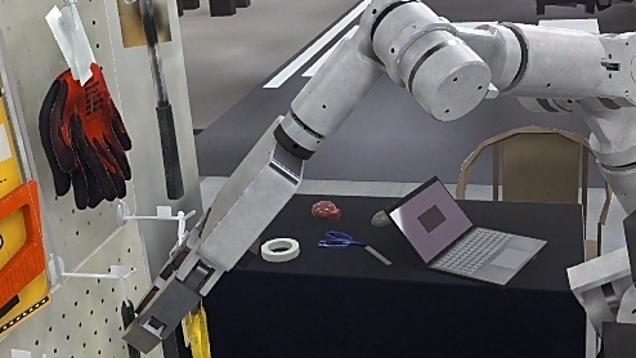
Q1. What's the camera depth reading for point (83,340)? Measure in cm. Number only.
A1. 103.4

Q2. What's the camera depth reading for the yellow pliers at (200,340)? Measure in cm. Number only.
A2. 115.0

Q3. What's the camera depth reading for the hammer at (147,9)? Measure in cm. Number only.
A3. 99.8

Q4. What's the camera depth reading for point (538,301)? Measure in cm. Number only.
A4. 222.7

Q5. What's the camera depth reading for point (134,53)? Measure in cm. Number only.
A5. 274.0

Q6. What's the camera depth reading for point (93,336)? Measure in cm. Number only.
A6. 105.8

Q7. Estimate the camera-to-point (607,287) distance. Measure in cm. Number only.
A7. 118.9

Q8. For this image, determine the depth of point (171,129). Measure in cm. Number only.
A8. 106.2

